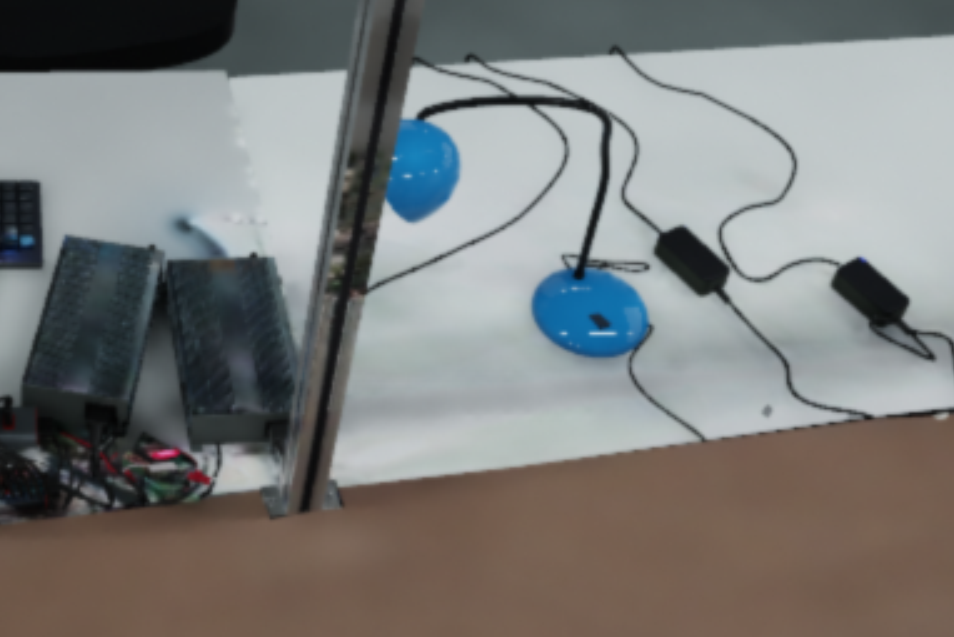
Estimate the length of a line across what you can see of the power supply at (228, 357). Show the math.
Real span ≈ 13.1 cm
Edge pixels: (177, 365), (294, 347)
Span in the image = √((294 - 177)² + (365 - 347)²) = 118 px
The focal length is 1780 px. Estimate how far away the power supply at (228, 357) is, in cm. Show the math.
Distance = focal length · real span / span in the image = 1780 · 13.1 / 118 = 197.6 cm
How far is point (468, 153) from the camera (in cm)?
231.6
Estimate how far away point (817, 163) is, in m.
2.411
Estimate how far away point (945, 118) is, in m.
2.519
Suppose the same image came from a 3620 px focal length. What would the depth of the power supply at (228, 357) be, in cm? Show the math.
Distance = focal length · real span / span in the image = 3620 · 13.1 / 118 = 401.9 cm
